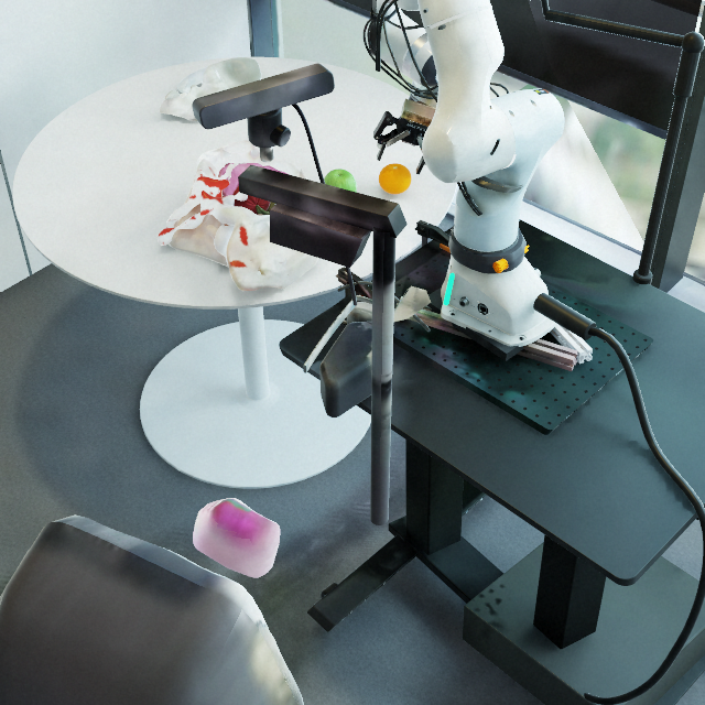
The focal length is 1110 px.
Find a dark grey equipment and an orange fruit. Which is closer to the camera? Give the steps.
Dark grey equipment: at (344, 378), depth ≈ 179.9 cm
Orange fruit: at (390, 181), depth ≈ 240.5 cm
Compare the depths: 179.9 < 240.5
Closer to the camera: dark grey equipment
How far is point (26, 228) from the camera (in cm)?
236.1
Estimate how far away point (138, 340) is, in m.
3.242
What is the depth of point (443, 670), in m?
2.441
